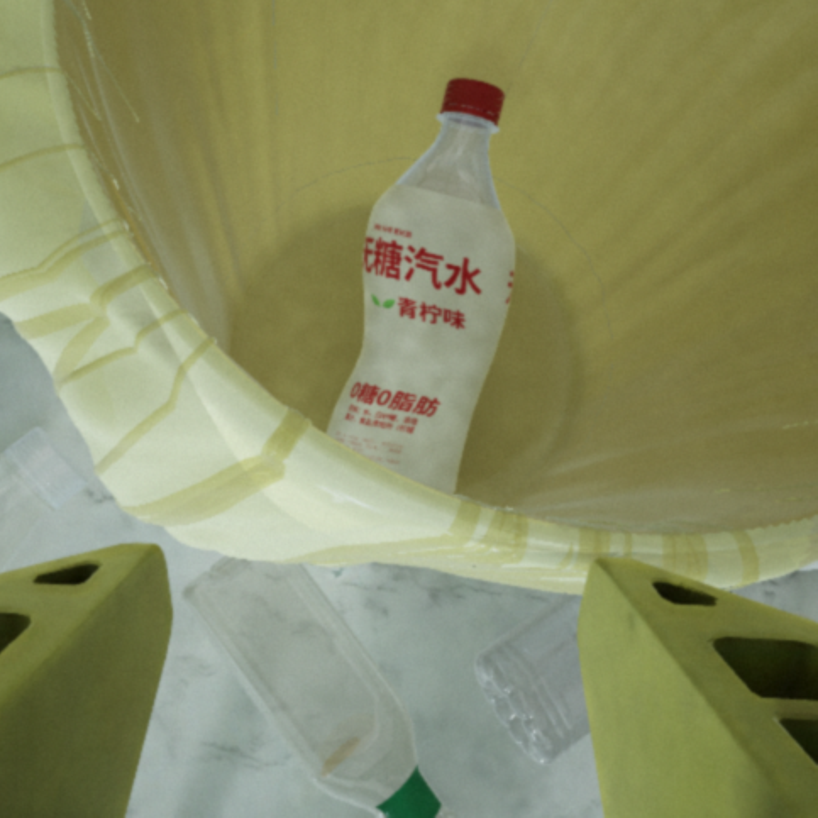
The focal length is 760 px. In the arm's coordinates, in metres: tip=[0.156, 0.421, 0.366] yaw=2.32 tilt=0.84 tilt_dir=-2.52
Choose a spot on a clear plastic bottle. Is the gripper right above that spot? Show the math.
Clear plastic bottle: at (326, 707)
Spot straight below the gripper: (287, 587)
Gap right in the image: about 0.022 m
Gap up in the image: about -0.053 m
Image right, in the arm's axes = (cos(yaw), sin(yaw)) = (cos(2.32), sin(2.32)) = (-0.681, 0.732)
Image up, in the arm's axes = (-sin(yaw), cos(yaw)) = (-0.732, -0.681)
Move = gap right * image right + gap up * image up = 0.022 * (-0.681, 0.732) + (-0.053) * (-0.732, -0.681) = (0.024, 0.052) m
Target = tip + move = (0.156, 0.421) + (0.024, 0.052) = (0.180, 0.473) m
Length of the move = sqrt(0.024^2 + 0.052^2) = 0.057 m
Lined up (within 0.02 m)? 0.057 >= 0.02, so no
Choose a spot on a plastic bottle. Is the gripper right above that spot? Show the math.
Plastic bottle: at (429, 241)
Spot straight below the gripper: (287, 587)
Gap right in the image: about 0.055 m
Gap up in the image: about 0.163 m
Image right, in the arm's axes = (cos(yaw), sin(yaw)) = (cos(2.32), sin(2.32)) = (-0.681, 0.732)
Image up, in the arm's axes = (-sin(yaw), cos(yaw)) = (-0.732, -0.681)
Move = gap right * image right + gap up * image up = 0.055 * (-0.681, 0.732) + 0.163 * (-0.732, -0.681) = (-0.157, -0.071) m
Target = tip + move = (0.156, 0.421) + (-0.157, -0.071) = (-0.001, 0.350) m
Length of the move = sqrt((-0.157)^2 + (-0.071)^2) = 0.172 m
Lined up (within 0.02 m)? 0.172 >= 0.02, so no
